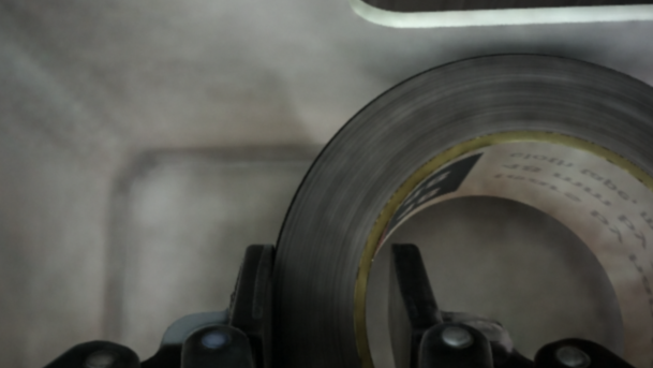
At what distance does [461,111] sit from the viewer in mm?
169

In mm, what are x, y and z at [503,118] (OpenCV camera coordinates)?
(41, -15, 169)

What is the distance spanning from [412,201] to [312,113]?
51mm

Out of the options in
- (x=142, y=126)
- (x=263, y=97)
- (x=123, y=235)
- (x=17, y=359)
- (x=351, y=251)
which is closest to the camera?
(x=351, y=251)

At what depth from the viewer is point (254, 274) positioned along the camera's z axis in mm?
153

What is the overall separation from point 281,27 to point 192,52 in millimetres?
26

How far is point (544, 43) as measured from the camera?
0.177 metres

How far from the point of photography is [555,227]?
24.7 centimetres

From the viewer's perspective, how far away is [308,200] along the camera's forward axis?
6.46 inches

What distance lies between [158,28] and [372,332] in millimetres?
124

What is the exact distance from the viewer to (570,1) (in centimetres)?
61.2

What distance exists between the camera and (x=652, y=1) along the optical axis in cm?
60.0

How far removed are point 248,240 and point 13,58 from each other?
0.340 ft

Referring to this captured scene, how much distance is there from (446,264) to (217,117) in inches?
3.56

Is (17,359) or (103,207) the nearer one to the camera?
(17,359)

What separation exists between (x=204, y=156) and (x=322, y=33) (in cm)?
9.8

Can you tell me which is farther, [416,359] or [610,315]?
[610,315]

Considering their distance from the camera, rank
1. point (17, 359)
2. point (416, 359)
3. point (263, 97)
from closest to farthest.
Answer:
point (416, 359) → point (17, 359) → point (263, 97)

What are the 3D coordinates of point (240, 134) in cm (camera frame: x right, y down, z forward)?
(-2.8, -1.6, 24.0)

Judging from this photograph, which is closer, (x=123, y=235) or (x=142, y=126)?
(x=142, y=126)

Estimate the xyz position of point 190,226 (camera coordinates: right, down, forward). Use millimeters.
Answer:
(-47, 15, 252)

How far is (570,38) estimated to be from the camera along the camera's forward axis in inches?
6.89

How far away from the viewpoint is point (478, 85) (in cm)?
17.0
